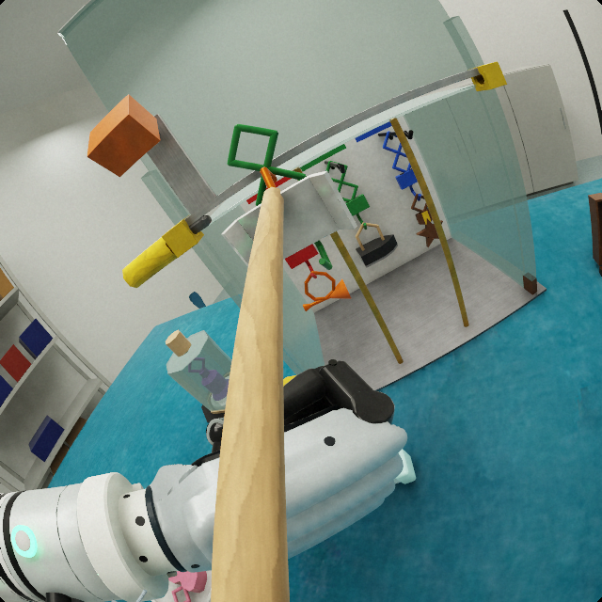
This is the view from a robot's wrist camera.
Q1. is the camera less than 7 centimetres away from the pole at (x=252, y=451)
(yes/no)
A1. Yes.

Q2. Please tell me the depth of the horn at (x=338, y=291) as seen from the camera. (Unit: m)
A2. I'd estimate 0.329 metres.

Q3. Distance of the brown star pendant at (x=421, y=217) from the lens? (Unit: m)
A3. About 0.351 metres.

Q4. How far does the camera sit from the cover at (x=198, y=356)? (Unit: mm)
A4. 327 millimetres, roughly.

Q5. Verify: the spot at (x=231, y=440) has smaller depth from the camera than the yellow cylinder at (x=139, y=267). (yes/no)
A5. Yes.

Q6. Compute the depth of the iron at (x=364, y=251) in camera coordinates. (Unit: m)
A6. It's 0.366 metres away.

